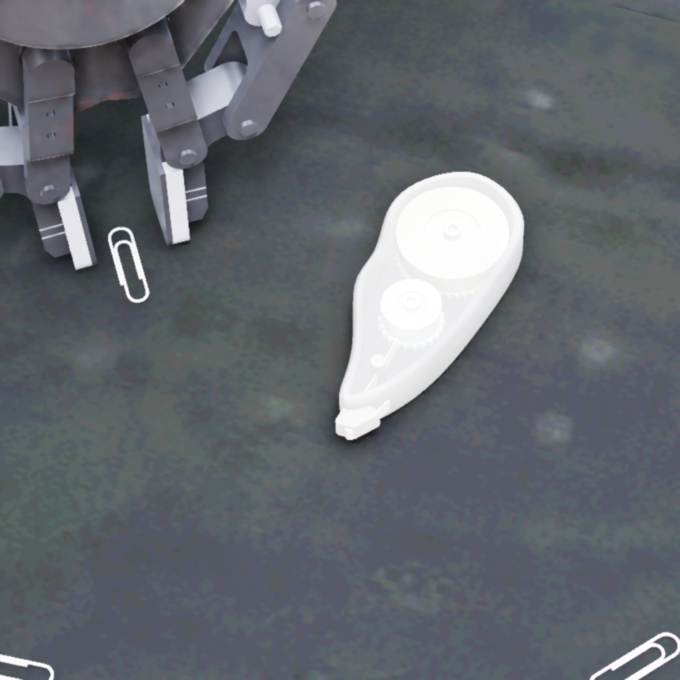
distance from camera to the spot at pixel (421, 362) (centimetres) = 68.4
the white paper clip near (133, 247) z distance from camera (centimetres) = 72.5
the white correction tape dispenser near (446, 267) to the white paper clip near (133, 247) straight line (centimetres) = 9.4
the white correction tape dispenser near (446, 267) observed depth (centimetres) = 70.2
